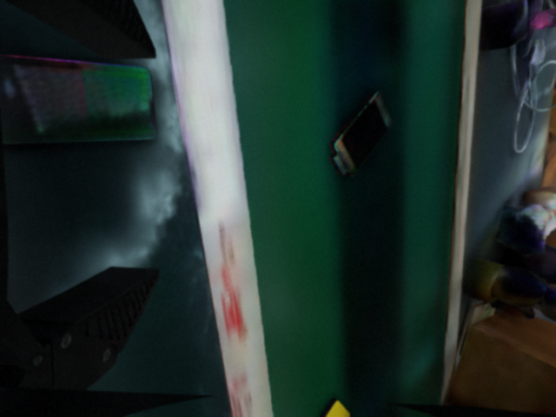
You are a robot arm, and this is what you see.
When the white rail seen at (228, 287) and point (302, 371) are compared by camera distance, the farther is point (302, 371).
Point (311, 227) has a depth from the camera of 37.1 cm.
The camera sees the white purple bag seen at (525, 233) at a depth of 65.2 cm.
Comparing point (113, 257) and point (274, 301), the more distant object is point (274, 301).
The distance from point (127, 373) to point (302, 371) is 20.8 cm.
